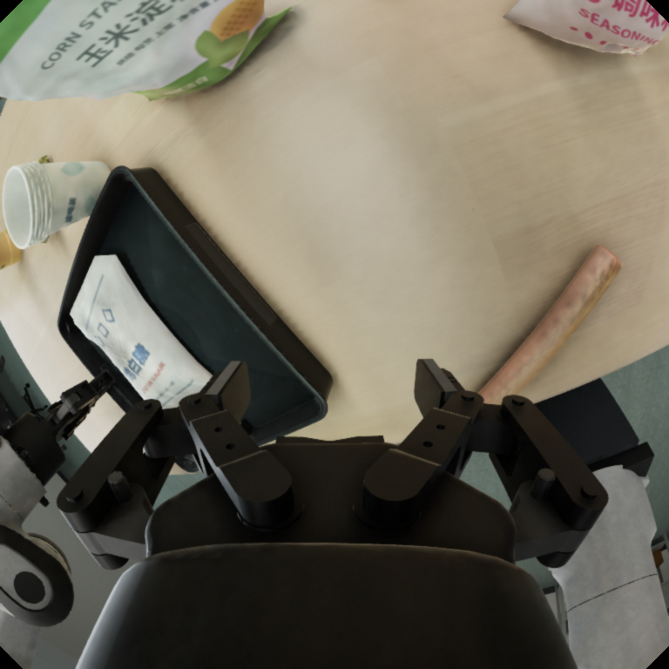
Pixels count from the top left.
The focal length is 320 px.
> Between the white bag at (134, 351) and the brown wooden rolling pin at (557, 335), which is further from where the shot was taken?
The white bag
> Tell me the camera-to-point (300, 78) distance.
16.5 centimetres
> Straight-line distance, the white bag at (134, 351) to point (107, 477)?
26.7 centimetres
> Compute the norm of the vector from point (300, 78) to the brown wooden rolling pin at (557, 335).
25.4 centimetres
